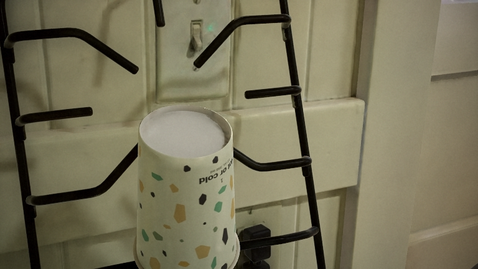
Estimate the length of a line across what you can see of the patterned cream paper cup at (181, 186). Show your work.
Actual size ≈ 6.3 cm
Edges: (137, 186), (233, 186)
Size in pixels = 233 − 137 = 96 px
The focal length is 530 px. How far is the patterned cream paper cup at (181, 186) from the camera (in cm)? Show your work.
Distance = focal length × actual size ÷ size in pixels = 530 × 6.3 ÷ 96 = 34.8 cm
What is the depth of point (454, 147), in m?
0.848
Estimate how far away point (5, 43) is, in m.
0.383
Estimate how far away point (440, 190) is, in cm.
86.6
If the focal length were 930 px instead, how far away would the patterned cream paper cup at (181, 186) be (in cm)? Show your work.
Distance = focal length × actual size ÷ size in pixels = 930 × 6.3 ÷ 96 = 61.0 cm
